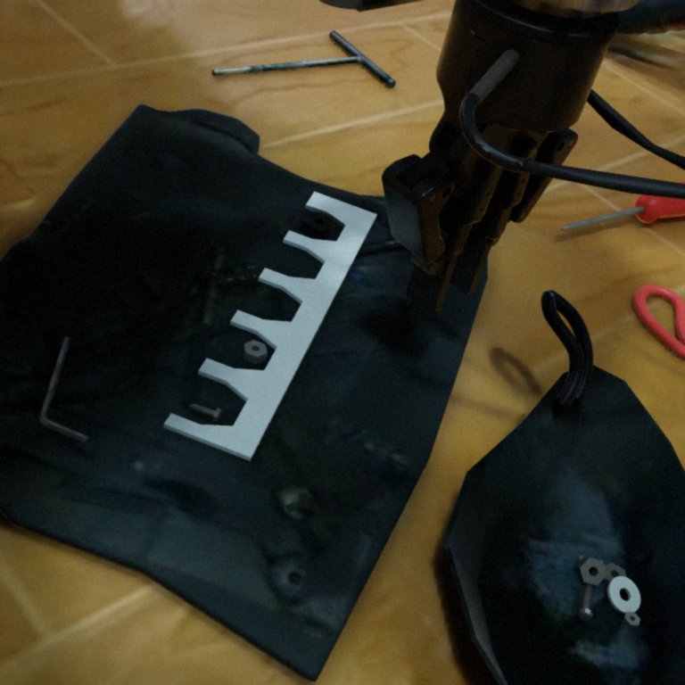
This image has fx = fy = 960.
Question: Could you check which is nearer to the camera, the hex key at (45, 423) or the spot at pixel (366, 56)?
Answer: The hex key at (45, 423).

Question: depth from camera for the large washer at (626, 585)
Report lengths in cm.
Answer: 50.6 centimetres.

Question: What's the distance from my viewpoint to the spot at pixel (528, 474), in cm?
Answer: 54.7 centimetres.

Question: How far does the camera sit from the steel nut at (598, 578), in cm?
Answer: 50.3 centimetres.

